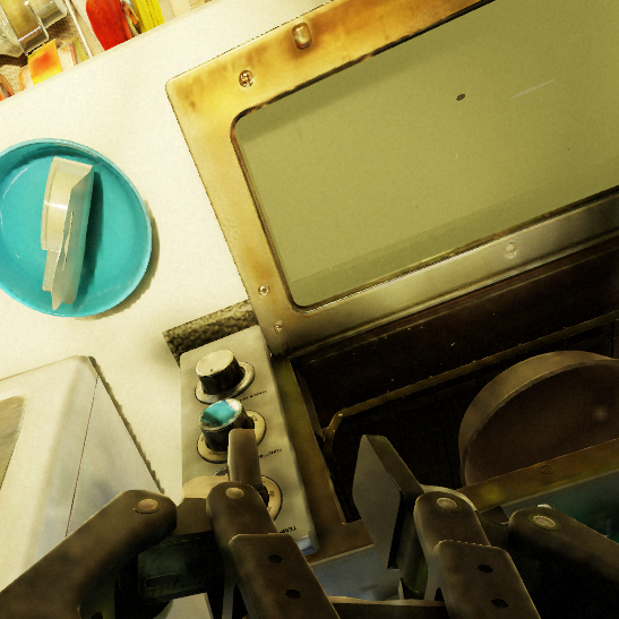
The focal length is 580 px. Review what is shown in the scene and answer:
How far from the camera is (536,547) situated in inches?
4.66

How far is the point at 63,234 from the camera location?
32.3cm

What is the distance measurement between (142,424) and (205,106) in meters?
0.285

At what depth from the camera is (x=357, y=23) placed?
0.352 metres

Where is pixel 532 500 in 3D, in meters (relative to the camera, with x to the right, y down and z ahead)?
(0.101, 0.090, 0.274)

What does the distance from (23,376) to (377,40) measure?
33.4cm

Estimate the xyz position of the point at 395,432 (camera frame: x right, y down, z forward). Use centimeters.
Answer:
(6.9, 10.4, 48.4)

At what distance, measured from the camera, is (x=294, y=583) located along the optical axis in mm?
84

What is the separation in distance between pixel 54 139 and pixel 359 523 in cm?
28.7

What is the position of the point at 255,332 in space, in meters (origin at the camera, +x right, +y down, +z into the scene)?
(-0.043, 0.019, 0.443)

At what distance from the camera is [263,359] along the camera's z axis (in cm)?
40.6

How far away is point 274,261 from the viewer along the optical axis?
0.395 metres

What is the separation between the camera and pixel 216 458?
1.062ft

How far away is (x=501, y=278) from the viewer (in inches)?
17.12

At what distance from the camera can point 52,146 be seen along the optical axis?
37.0 centimetres

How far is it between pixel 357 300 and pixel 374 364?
2.19 inches

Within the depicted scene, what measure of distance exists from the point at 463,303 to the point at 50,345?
32.2 centimetres
